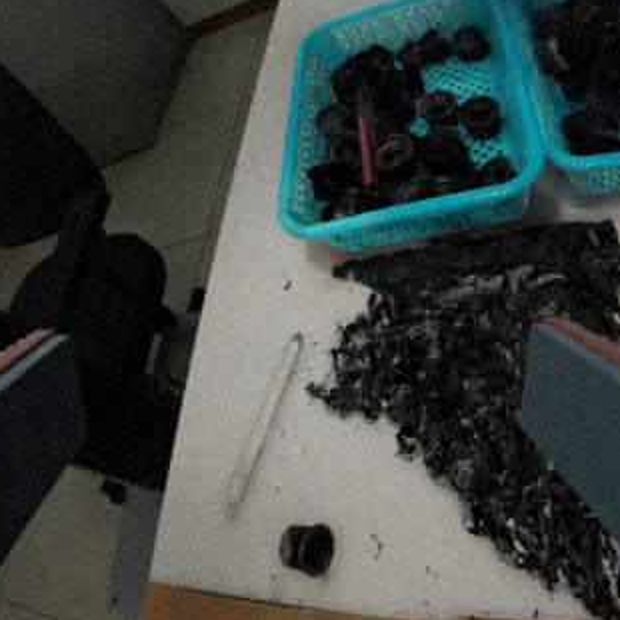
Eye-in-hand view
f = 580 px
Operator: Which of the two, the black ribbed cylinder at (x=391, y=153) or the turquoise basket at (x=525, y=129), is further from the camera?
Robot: the black ribbed cylinder
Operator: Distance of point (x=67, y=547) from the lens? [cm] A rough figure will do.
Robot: about 148 cm
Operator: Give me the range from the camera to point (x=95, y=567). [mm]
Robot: about 1402 mm
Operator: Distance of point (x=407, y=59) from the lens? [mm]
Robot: about 537 mm
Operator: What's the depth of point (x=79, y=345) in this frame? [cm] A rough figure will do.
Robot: about 106 cm
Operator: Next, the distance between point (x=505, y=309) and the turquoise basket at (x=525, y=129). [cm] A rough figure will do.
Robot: about 13 cm
